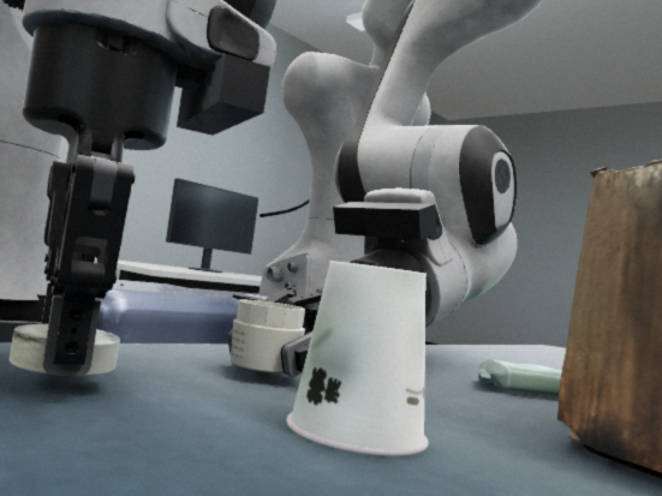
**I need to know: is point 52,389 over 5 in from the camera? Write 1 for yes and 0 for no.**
1

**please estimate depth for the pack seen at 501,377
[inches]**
19.7 in

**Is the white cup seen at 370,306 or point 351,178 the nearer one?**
The white cup seen at 370,306

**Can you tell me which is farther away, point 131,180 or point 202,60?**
Point 202,60

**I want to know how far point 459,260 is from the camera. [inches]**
21.1 in

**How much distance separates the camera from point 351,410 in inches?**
10.9 in

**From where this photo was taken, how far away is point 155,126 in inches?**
11.7 in

